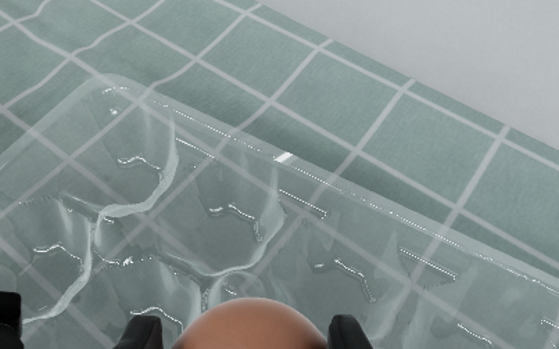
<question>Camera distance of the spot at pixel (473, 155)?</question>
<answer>Depth: 7.9 inches.</answer>
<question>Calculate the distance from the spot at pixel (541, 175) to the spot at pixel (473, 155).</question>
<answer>Approximately 1.1 inches.</answer>
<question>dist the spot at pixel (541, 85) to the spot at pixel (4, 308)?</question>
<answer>~7.7 inches</answer>
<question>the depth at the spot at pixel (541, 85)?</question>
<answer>The depth is 7.5 inches.</answer>
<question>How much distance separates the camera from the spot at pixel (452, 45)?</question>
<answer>8.0 inches or so.</answer>
